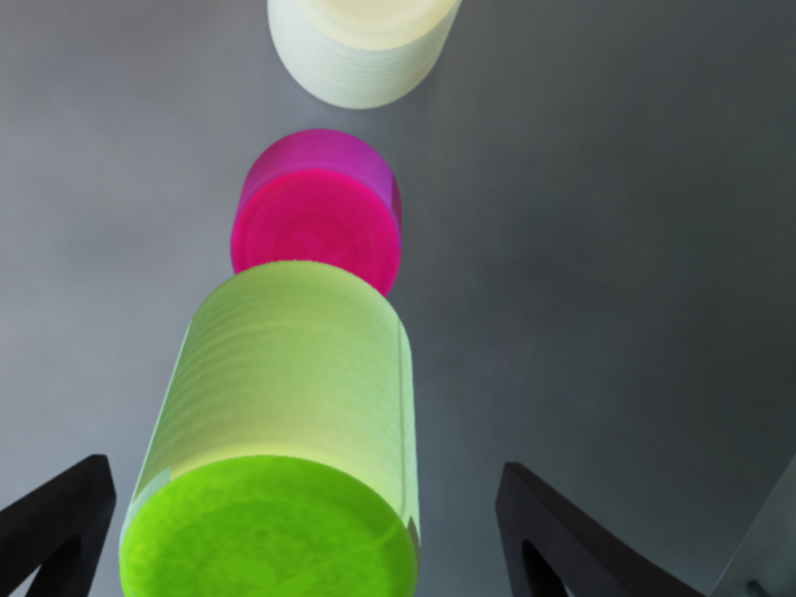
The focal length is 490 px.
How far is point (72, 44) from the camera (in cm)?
20.5
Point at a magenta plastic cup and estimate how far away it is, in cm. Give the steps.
Location: (305, 174)
Edges: (240, 195), (401, 220)
Span in the image = sqrt((401 - 240)^2 + (220 - 195)^2) = 163 px
Physical span: about 5.2 cm
Distance from the camera = focal length * physical span / span in the image = 490 * 5.2 / 163 = 15.6 cm
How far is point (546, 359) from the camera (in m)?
0.26
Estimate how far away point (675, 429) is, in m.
0.27
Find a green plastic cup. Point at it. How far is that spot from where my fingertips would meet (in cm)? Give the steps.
Where the fingertips would meet: pixel (308, 481), depth: about 10.7 cm
Green plastic cup: pixel (264, 395), depth: about 9.1 cm
Forward = object depth - fingertip depth = 9.1 - 10.7 = -1.6 cm
Right of the fingertips: about -0.7 cm
Down from the fingertips: about -2.1 cm
Straight-line distance = sqrt(forward^2 + right^2 + down^2) = sqrt((-1.6)^2 + (-0.7)^2 + (-2.1)^2) = 2.7 cm
